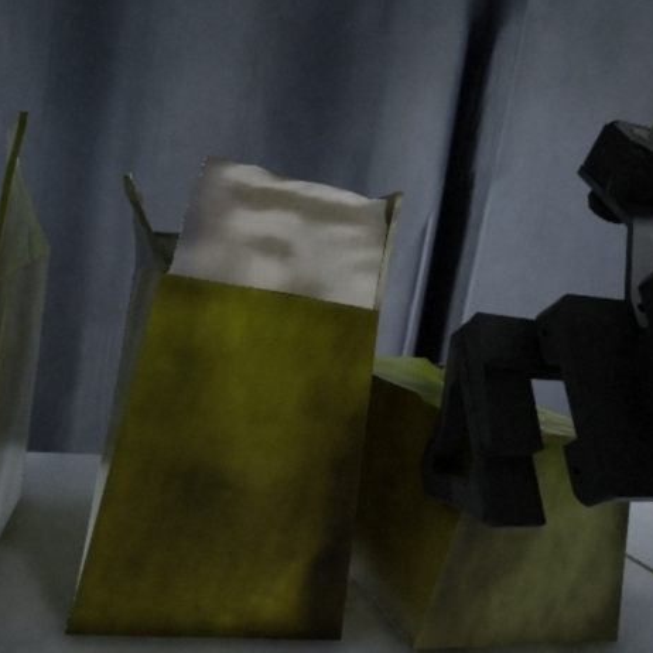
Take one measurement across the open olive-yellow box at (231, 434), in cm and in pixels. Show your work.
Actual size ≈ 17.3 cm
Edge pixels: (206, 637), (265, 169)
Apparent size = √((265 − 206)² + (637 − 169)²) = 472 px
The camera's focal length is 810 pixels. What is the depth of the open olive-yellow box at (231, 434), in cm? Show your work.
Depth = focal length × actual size ÷ apparent size = 810 × 17.3 ÷ 472 = 29.7 cm
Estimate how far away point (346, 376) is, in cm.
29.4
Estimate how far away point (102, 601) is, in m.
0.284
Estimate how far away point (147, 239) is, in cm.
27.8
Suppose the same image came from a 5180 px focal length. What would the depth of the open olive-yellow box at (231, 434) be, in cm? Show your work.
Depth = focal length × actual size ÷ apparent size = 5180 × 17.3 ÷ 472 = 189.9 cm
